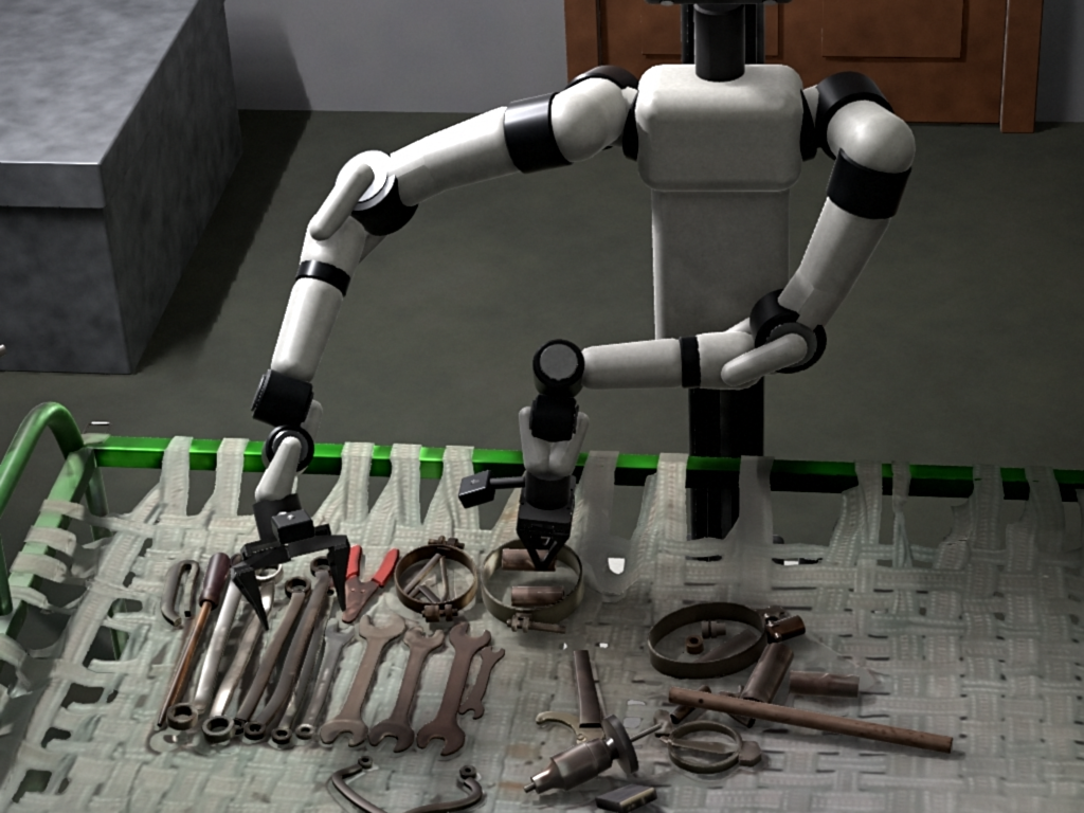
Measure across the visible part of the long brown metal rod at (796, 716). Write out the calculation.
Real size ≈ 33.5 cm
Endpoints: (669, 694), (952, 745)
Size in pixels = sqrt((952 - 669)^2 + (745 - 694)^2) = 288 px
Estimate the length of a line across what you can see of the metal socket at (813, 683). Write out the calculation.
Real size ≈ 8.1 cm
Endpoints: (789, 682), (858, 687)
Size in pixels = sqrt((858 - 789)^2 + (687 - 682)^2) = 69 px
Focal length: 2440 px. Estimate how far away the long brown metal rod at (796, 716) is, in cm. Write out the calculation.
Depth = focal length * real size / size in pixels = 2440 * 33.5 / 288 = 283.8 cm
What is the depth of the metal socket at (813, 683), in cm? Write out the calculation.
Depth = focal length * real size / size in pixels = 2440 * 8.1 / 69 = 286.4 cm
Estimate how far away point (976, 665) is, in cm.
293.7
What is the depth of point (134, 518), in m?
3.221
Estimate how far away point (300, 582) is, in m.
3.116
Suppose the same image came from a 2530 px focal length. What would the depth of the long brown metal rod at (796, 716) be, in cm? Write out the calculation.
Depth = focal length * real size / size in pixels = 2530 * 33.5 / 288 = 294.3 cm
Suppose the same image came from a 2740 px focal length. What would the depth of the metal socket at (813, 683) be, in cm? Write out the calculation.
Depth = focal length * real size / size in pixels = 2740 * 8.1 / 69 = 321.7 cm
